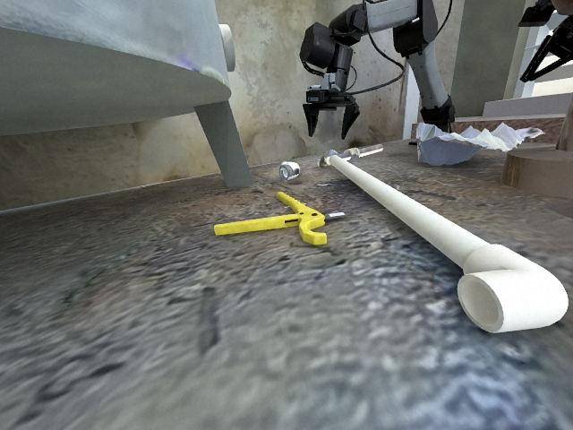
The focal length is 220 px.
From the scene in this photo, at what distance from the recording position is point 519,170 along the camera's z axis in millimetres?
359

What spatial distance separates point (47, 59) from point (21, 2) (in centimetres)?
5.3

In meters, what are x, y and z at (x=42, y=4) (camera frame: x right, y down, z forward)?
(-0.132, -0.114, 0.119)

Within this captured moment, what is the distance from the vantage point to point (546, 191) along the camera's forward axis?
13.02 inches

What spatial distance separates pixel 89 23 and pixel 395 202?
0.327 metres

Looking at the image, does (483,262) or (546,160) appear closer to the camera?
(483,262)

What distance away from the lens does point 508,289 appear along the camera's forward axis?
0.133m

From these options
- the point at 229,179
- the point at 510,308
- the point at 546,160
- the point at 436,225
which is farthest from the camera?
the point at 229,179

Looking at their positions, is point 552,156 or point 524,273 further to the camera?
point 552,156

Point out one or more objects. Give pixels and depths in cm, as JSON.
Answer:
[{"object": "pvc fitting", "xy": [293, 170], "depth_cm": 58.7}, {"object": "white plastic bag", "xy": [446, 148], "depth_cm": 51.6}, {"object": "yellow pipe cutter", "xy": [309, 215], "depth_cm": 32.3}, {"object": "white pvc pipe", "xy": [515, 294], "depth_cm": 13.1}]

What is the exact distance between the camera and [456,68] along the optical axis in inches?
43.21

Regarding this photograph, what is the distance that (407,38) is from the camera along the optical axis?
24.38 inches

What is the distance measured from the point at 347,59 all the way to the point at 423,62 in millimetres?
294

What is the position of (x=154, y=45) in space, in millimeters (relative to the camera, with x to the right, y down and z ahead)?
(-107, -137, 178)

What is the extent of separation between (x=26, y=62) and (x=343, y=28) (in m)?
0.570

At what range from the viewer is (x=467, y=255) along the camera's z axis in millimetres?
181

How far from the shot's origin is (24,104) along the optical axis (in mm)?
306

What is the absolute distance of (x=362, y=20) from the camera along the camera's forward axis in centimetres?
49.2
